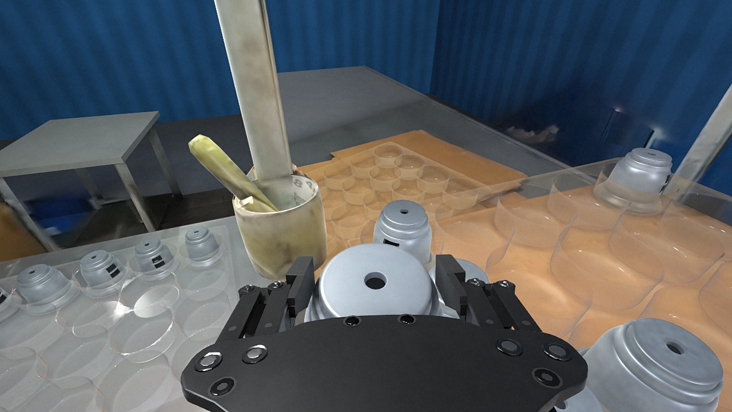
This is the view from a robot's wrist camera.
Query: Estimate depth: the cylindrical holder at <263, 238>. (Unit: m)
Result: 0.303
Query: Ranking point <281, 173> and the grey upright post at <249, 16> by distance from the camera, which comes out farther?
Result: point <281, 173>
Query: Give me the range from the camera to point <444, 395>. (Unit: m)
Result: 0.059
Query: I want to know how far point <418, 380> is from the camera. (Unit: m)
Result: 0.063
